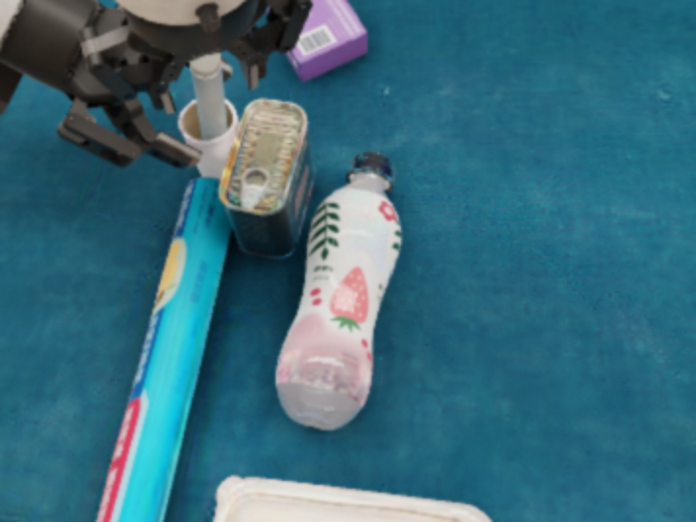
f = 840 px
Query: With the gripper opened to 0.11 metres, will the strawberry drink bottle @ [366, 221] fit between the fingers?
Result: Yes
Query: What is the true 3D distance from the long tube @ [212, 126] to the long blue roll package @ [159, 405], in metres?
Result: They're about 0.209 metres apart.
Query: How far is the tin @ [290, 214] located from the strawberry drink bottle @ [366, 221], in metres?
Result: That's roughly 0.062 metres.
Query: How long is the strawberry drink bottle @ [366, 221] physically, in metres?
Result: It's 0.200 metres long.
